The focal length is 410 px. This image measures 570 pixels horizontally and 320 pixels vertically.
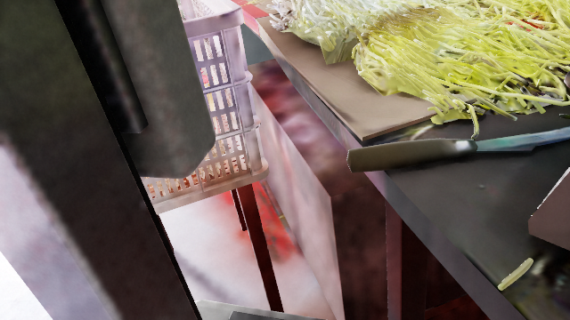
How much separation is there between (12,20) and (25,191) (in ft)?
0.417

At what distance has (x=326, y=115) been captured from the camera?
0.445 metres

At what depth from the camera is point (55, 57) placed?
1.065 feet

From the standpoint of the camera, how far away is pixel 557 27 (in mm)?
466

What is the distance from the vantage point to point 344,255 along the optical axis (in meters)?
0.918

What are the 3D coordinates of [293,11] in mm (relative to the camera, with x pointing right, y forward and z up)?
(14, 689, 252)

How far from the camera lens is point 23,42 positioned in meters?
0.298

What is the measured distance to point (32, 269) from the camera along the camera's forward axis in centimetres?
38.9

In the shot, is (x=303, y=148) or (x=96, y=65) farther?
(x=303, y=148)

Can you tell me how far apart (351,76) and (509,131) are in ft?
0.631

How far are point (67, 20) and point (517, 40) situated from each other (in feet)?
1.472

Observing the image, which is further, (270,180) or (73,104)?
(270,180)

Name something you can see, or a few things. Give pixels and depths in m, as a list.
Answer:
- dark knife [415, 154]: 0.318 m
- dark red bar [248, 219]: 0.959 m

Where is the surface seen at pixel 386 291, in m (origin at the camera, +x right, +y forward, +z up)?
(0.257, 1.035, -0.334)

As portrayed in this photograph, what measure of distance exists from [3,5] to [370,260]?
0.855m

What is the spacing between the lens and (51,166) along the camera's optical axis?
0.324m

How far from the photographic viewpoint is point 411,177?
0.316 metres

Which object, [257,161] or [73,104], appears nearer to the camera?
[73,104]
